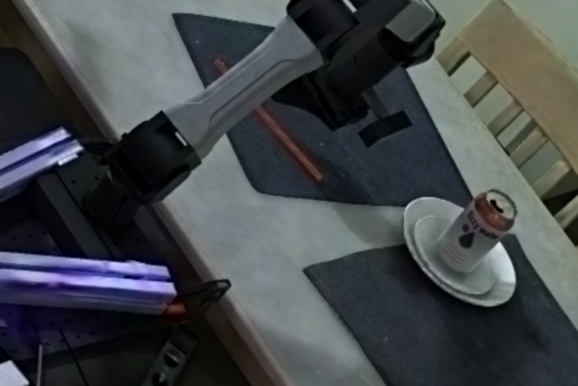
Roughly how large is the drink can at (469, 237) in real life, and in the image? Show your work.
Actual size ≈ 13.1 cm
Edges: (445, 265), (508, 196)
Size in the image = sqrt((508 - 445)^2 + (265 - 196)^2) = 93 px
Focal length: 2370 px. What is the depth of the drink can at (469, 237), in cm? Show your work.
Depth = focal length * actual size / size in the image = 2370 * 13.1 / 93 = 333.8 cm
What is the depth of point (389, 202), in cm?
337.5
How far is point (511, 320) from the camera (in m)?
3.37
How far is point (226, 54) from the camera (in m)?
3.37
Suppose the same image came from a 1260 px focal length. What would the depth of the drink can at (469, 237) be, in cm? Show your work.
Depth = focal length * actual size / size in the image = 1260 * 13.1 / 93 = 177.5 cm
